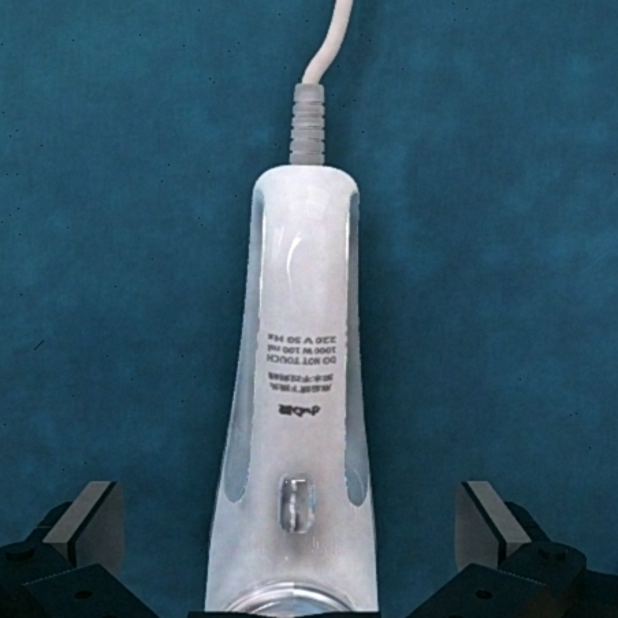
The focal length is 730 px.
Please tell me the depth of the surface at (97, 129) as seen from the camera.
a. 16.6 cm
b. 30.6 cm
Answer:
b
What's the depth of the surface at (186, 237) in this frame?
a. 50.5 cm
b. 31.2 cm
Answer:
b
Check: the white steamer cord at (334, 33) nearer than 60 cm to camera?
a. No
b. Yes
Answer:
b
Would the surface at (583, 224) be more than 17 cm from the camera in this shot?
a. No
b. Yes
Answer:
b
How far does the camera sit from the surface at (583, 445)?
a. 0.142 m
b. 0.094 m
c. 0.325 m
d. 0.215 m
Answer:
c
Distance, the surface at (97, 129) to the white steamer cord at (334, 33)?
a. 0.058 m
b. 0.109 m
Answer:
b
